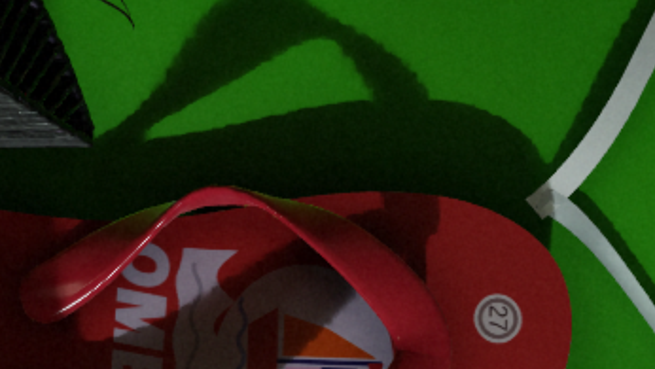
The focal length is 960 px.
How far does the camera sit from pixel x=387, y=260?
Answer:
19.1 centimetres
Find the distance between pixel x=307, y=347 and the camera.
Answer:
20.7 centimetres
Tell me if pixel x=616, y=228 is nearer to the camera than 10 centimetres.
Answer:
no
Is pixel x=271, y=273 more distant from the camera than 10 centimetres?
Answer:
yes
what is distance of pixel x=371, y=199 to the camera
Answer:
21.6 centimetres
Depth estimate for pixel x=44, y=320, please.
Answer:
20.0 centimetres
